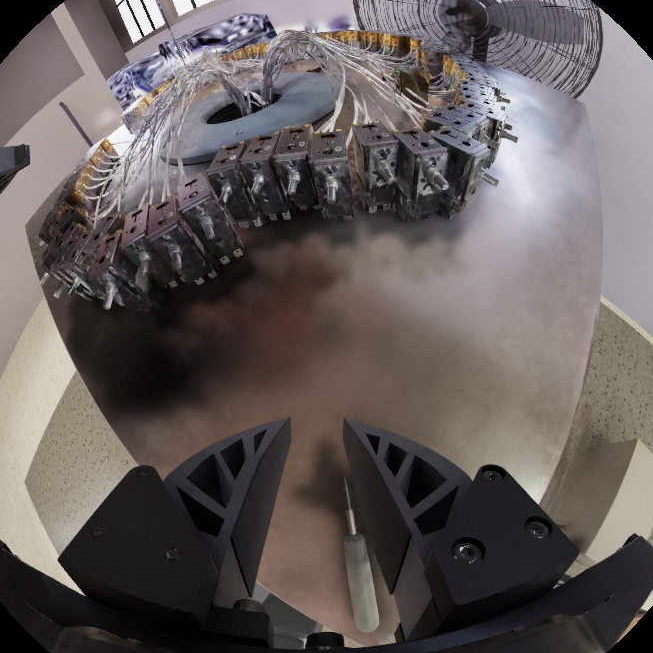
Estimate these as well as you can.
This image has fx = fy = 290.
Could you estimate how far the spot at pixel (248, 320) is from the camera (centimeters)?
Answer:
The spot at pixel (248, 320) has a depth from the camera of 19.6 centimeters.
The spot at pixel (576, 280) is how far from the camera (centimeters)?
Answer:
The spot at pixel (576, 280) has a depth from the camera of 17.1 centimeters.
For this image, determine the depth of the spot at pixel (602, 379). In centimeters, please.
Answer:
From the lens, the spot at pixel (602, 379) is about 89.3 centimeters away.
Roughly how much farther back than the spot at pixel (266, 548) is the spot at pixel (418, 288) (centimeters)?
Answer:
Taking the spot at pixel (266, 548) as the reference, the spot at pixel (418, 288) is farther away by 5.5 centimeters.
distance the spot at pixel (447, 139) and the spot at pixel (248, 320)
In centimeters, please.
Answer:
The spot at pixel (248, 320) lies at a distance from the spot at pixel (447, 139) of about 18.4 centimeters.
Depth reading at the spot at pixel (447, 139) (centimeters)?
Answer:
The estimated depth of the spot at pixel (447, 139) from the camera is 15.4 centimeters.
So how far away from us is the spot at pixel (556, 297) in this picture (centimeters)?
Answer:
From where the picture was taken, the spot at pixel (556, 297) is about 16.9 centimeters away.
